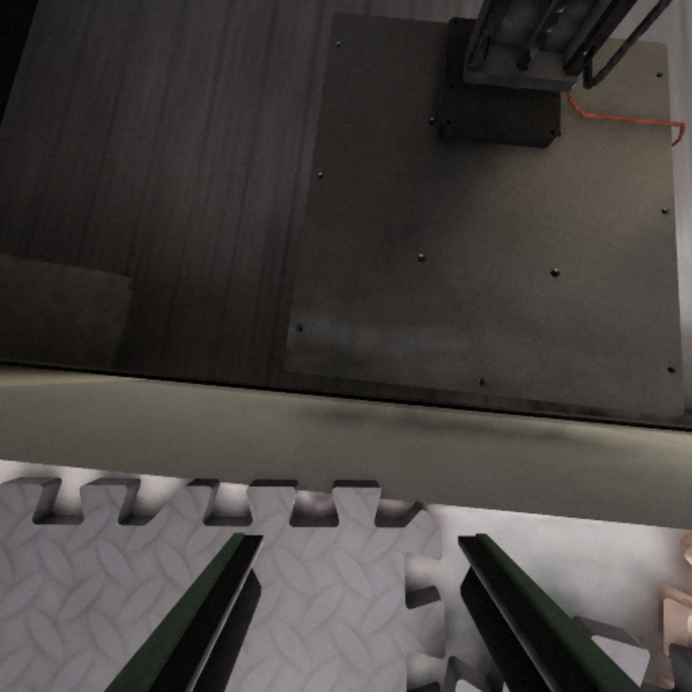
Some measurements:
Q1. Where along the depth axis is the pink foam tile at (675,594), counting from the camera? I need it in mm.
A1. 123 mm

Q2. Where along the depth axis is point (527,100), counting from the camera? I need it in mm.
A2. 331 mm

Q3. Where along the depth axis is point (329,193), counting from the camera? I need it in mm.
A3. 332 mm

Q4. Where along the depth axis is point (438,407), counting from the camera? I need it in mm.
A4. 586 mm

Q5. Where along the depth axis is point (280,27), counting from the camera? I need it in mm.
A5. 800 mm

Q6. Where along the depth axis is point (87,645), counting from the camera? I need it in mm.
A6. 117 mm

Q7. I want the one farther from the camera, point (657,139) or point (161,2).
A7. point (161,2)

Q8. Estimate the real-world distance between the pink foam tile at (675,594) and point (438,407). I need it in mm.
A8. 467 mm

